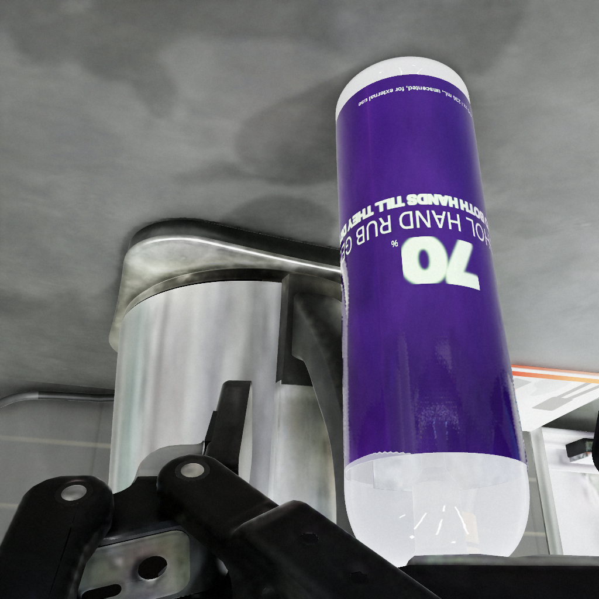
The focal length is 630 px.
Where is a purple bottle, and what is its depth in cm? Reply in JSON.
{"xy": [425, 298], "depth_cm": 16.5}
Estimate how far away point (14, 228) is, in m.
0.303
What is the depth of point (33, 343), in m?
0.426
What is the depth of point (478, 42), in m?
0.205
